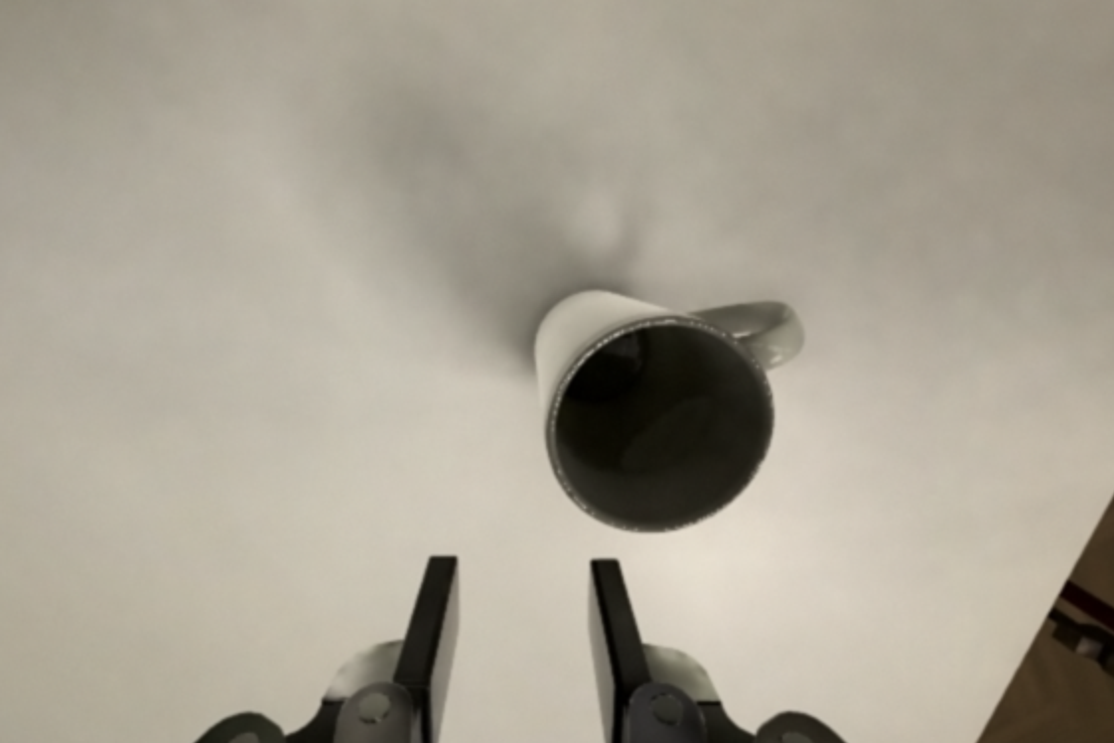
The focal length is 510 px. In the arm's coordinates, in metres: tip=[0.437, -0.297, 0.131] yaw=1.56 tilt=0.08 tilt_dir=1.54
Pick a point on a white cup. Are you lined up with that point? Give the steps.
White cup: at (664, 449)
Going straight down, the gripper lands at: (500, 373)
Offset right in the picture ≈ 0.074 m
Offset up in the picture ≈ -0.013 m
Picture right, in the arm's axes = (cos(yaw), sin(yaw)) = (cos(1.56), sin(1.56)) = (0.011, 1.000)
Picture up, in the arm's axes = (-sin(yaw), cos(yaw)) = (-1.000, 0.011)
Move = offset right × picture right + offset up × picture up = 0.074 × (0.011, 1.000) + (-0.013) × (-1.000, 0.011) = (0.014, 0.074) m
Target = tip + move = (0.437, -0.297) + (0.014, 0.074) = (0.451, -0.223) m
Distance to move = √(0.014² + 0.074²) = 0.075 m
Lined up (within 0.02 m)? 0.075 ≥ 0.02, so no
